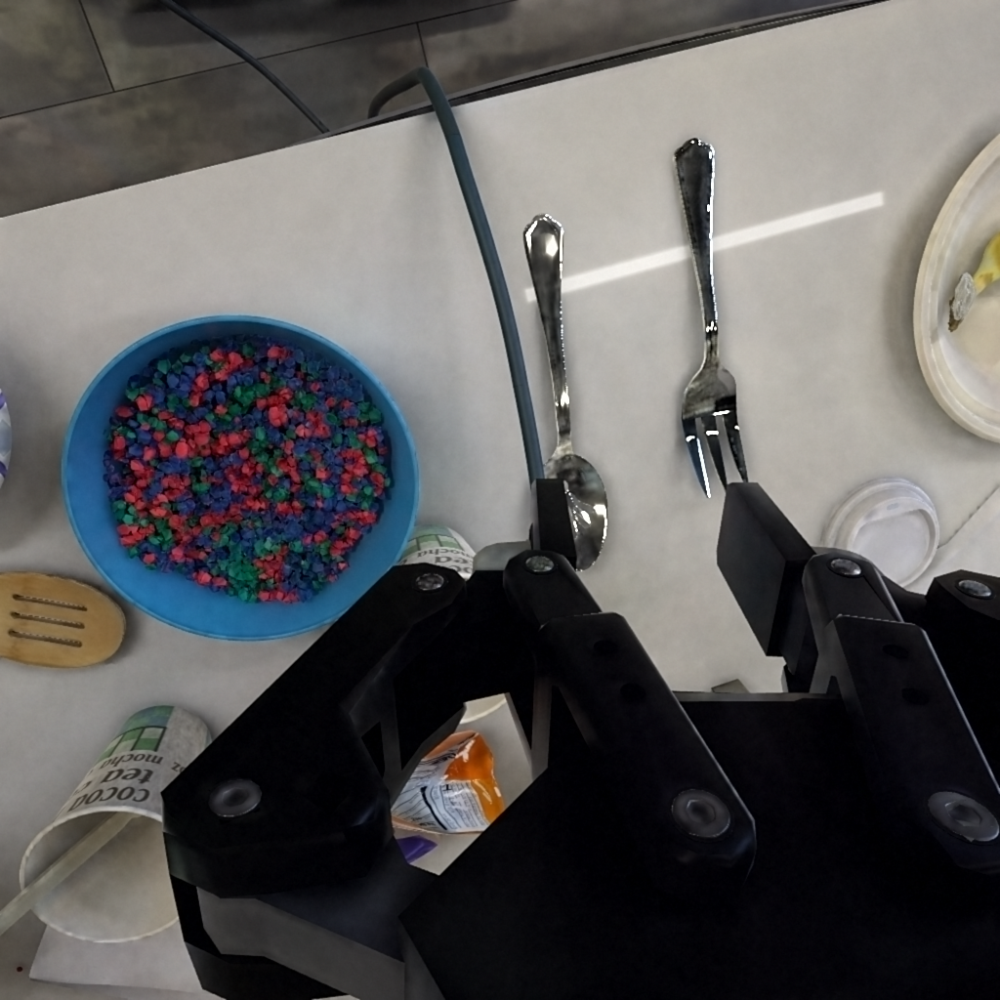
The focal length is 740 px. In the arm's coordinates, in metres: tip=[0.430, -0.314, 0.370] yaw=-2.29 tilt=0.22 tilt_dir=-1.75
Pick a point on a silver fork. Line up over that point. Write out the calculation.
Silver fork: pixel (689, 178)
Going straight down, the gripper lands at: (458, 352)
Gap right in the picture ≈ 0.136 m
Gap up in the picture ≈ 0.102 m
Picture right, in the arm's axes = (cos(yaw), sin(yaw)) = (cos(-2.29), sin(-2.29)) = (-0.659, -0.752)
Picture up, in the arm's axes = (-sin(yaw), cos(yaw)) = (0.752, -0.659)
Move = gap right × picture right + gap up × picture up = 0.136 × (-0.659, -0.752) + 0.102 × (0.752, -0.659) = (-0.013, -0.169) m
Target = tip + move = (0.430, -0.314) + (-0.013, -0.169) = (0.417, -0.483) m
Distance to move = √((-0.013)² + (-0.169)²) = 0.169 m
Lined up before the move (within 0.02 m)? 0.169 ≥ 0.02, so no
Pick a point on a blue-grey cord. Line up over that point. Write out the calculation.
Blue-grey cord: pixel (454, 136)
Going straight down, the gripper lands at: (458, 352)
Gap right in the picture ≈ -0.007 m
Gap up in the picture ≈ 0.115 m
Picture right, in the arm's axes = (cos(yaw), sin(yaw)) = (cos(-2.29), sin(-2.29)) = (-0.659, -0.752)
Picture up, in the arm's axes = (-sin(yaw), cos(yaw)) = (0.752, -0.659)
Move = gap right × picture right + gap up × picture up = -0.007 × (-0.659, -0.752) + 0.115 × (0.752, -0.659) = (0.091, -0.071) m
Target = tip + move = (0.430, -0.314) + (0.091, -0.071) = (0.521, -0.385) m
Distance to move = √(0.091² + (-0.071)²) = 0.115 m
Lined up before the move (within 0.02 m)? 0.115 ≥ 0.02, so no
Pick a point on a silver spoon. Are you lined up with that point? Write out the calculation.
Silver spoon: pixel (592, 487)
Going straight down, the gripper lands at: (458, 352)
Gap right in the picture ≈ 0.088 m
Gap up in the picture ≈ -0.087 m
Picture right, in the arm's axes = (cos(yaw), sin(yaw)) = (cos(-2.29), sin(-2.29)) = (-0.659, -0.752)
Picture up, in the arm's axes = (-sin(yaw), cos(yaw)) = (0.752, -0.659)
Move = gap right × picture right + gap up × picture up = 0.088 × (-0.659, -0.752) + (-0.087) × (0.752, -0.659) = (-0.123, -0.009) m
Target = tip + move = (0.430, -0.314) + (-0.123, -0.009) = (0.307, -0.323) m
Distance to move = √((-0.123)² + (-0.009)²) = 0.123 m
Lined up (within 0.02 m)? 0.123 ≥ 0.02, so no
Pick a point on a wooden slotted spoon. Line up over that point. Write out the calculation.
Wooden slotted spoon: pixel (95, 631)
Going straight down, the gripper lands at: (458, 352)
Gap right in the picture ≈ -0.224 m
Gap up in the picture ≈ -0.165 m
Picture right, in the arm's axes = (cos(yaw), sin(yaw)) = (cos(-2.29), sin(-2.29)) = (-0.659, -0.752)
Picture up, in the arm's axes = (-sin(yaw), cos(yaw)) = (0.752, -0.659)
Move = gap right × picture right + gap up × picture up = -0.224 × (-0.659, -0.752) + (-0.165) × (0.752, -0.659) = (0.024, 0.277) m
Target = tip + move = (0.430, -0.314) + (0.024, 0.277) = (0.454, -0.037) m
Distance to move = √(0.024² + 0.277²) = 0.278 m
Lined up before the move (within 0.02 m)? 0.278 ≥ 0.02, so no
